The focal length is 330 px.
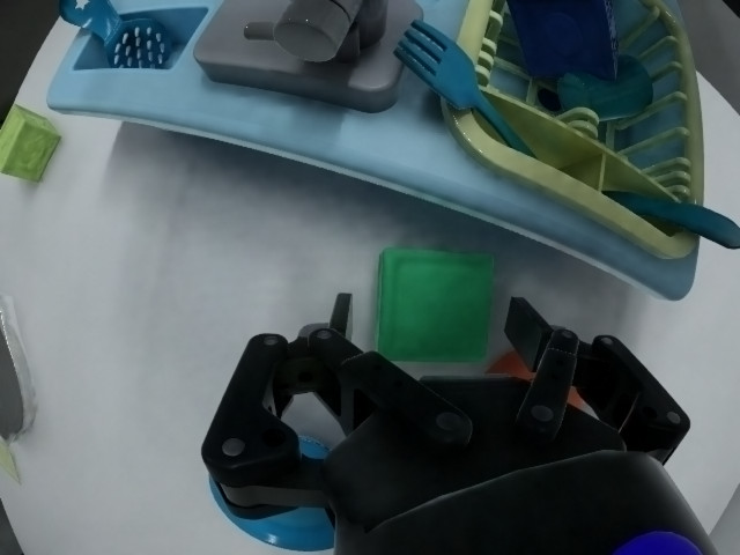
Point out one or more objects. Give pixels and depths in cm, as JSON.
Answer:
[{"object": "green block", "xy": [412, 305], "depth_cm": 15.4}, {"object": "blue toy fork", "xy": [458, 82], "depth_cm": 9.3}, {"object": "yellow-green block", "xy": [30, 146], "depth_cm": 17.2}, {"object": "teal toy tumbler", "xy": [583, 89], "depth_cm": 13.1}, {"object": "blue toy utensil", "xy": [666, 208], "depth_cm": 10.5}, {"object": "yellow-green dish rack", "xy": [570, 167], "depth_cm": 13.0}]

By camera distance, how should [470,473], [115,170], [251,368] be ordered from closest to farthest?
[470,473], [251,368], [115,170]

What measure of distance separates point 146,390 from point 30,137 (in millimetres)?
259

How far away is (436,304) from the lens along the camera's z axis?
0.15 m

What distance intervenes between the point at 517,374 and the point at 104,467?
37.5 cm

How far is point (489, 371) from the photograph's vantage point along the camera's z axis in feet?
0.67

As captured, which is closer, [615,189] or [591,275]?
[615,189]

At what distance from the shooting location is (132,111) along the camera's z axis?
110 mm

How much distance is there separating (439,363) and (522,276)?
0.08 meters

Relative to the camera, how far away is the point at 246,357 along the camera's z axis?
9.7cm

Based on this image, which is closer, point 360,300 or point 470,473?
point 470,473

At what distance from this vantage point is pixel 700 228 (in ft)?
0.31

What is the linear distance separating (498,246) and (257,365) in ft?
0.56

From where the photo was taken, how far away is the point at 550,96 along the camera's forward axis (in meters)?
0.17

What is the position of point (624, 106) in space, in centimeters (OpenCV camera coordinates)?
(14.5, -9.7, 13.0)

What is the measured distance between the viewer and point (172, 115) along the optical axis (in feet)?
0.36

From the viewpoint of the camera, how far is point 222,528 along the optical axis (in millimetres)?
210

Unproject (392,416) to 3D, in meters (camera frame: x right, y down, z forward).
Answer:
(0.006, 0.035, 0.077)
